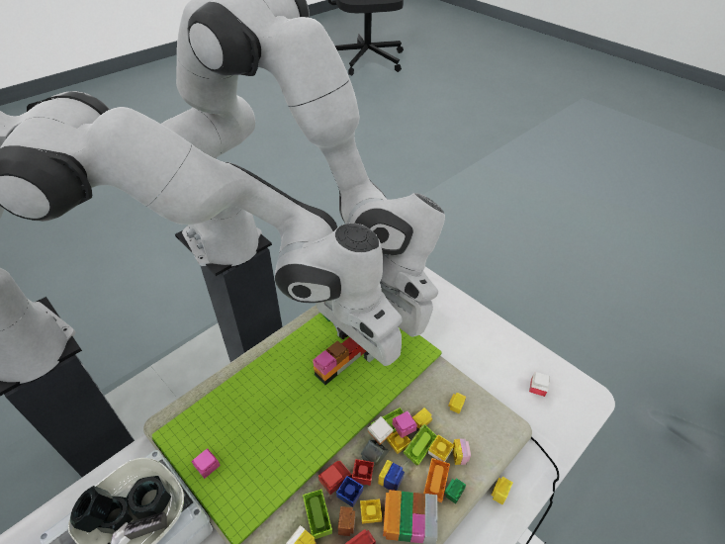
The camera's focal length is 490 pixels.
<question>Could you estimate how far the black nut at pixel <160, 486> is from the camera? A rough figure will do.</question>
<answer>0.75 metres</answer>
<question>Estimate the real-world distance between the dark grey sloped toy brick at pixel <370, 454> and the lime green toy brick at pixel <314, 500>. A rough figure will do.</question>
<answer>0.12 metres</answer>
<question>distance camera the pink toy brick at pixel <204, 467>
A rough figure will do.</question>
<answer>0.81 metres</answer>
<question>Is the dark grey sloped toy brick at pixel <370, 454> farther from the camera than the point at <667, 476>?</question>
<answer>No</answer>
